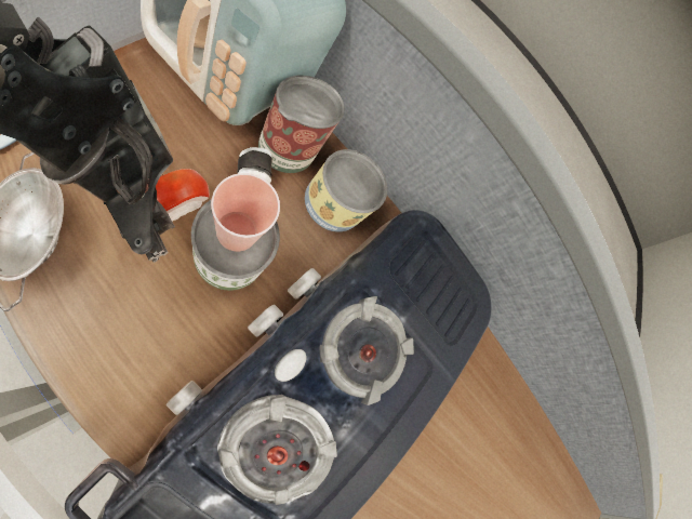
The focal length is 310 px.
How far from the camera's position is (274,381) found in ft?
0.69

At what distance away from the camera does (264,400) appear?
0.20 metres

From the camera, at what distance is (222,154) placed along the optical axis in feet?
0.92

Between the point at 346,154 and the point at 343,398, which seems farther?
the point at 346,154

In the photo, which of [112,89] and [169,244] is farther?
[169,244]

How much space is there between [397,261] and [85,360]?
0.948ft

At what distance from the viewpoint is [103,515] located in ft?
0.40

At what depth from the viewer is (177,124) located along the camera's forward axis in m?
0.27

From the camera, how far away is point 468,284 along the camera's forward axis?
312mm

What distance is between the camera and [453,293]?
0.30m

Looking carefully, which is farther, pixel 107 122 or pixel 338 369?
pixel 338 369

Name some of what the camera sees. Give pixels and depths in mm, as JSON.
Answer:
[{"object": "red tomato sauce can", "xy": [298, 140], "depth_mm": 254}, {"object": "pink tumbler", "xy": [243, 203], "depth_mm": 218}, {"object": "dark blue stove", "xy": [279, 416], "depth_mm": 195}]

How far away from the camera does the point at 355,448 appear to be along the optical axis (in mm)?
221

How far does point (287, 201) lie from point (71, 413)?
11.11 inches

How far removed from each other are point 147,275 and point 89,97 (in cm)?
18.7

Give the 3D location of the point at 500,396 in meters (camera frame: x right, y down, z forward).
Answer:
(0.208, 0.184, 0.359)

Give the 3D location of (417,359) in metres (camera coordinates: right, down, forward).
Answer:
(0.065, 0.090, 0.267)

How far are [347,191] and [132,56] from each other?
314 mm
